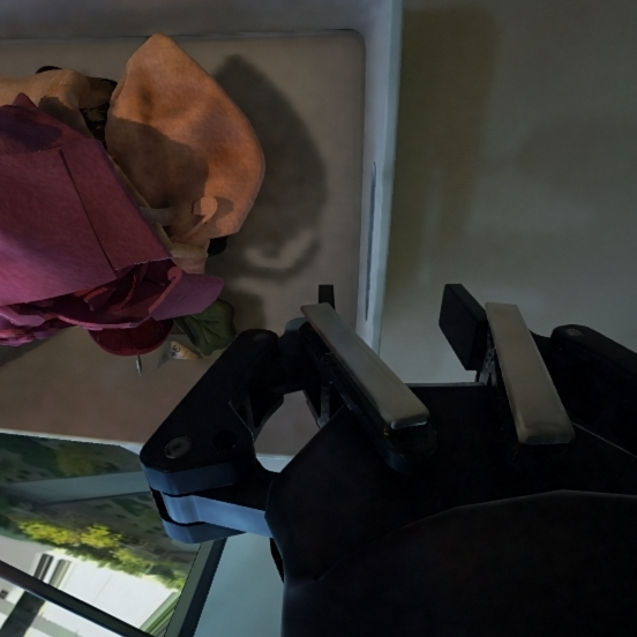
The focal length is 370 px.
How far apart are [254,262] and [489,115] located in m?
0.233

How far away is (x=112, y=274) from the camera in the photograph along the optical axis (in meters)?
0.191

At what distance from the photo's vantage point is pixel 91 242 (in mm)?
181

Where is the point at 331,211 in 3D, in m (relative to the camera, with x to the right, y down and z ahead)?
(0.012, -0.096, 0.336)

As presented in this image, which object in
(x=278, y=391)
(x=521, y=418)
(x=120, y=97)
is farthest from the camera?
(x=120, y=97)

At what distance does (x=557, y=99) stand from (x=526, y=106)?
0.021 m

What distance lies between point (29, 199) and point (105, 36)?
21.2cm

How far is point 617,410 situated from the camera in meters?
0.103

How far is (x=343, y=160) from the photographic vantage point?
31.6 cm

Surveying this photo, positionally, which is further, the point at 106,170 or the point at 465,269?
the point at 465,269

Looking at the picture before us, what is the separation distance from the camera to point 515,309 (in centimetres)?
11.6

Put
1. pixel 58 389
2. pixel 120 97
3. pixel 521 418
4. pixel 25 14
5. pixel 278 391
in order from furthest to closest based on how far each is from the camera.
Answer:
pixel 58 389, pixel 25 14, pixel 120 97, pixel 278 391, pixel 521 418

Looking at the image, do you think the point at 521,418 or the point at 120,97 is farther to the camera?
the point at 120,97

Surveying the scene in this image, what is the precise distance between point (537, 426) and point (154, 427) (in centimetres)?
29.1

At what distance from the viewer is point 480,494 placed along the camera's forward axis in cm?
6.9

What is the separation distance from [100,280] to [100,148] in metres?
0.064

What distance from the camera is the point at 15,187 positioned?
0.161m

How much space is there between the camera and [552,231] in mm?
325

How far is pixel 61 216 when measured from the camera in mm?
173

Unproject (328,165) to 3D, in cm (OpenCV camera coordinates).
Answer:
(0.8, -13.0, 31.9)

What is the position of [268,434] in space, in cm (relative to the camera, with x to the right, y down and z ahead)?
(-3.9, 9.1, 28.4)

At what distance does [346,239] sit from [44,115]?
0.755 ft

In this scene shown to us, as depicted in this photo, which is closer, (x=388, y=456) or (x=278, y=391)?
(x=388, y=456)
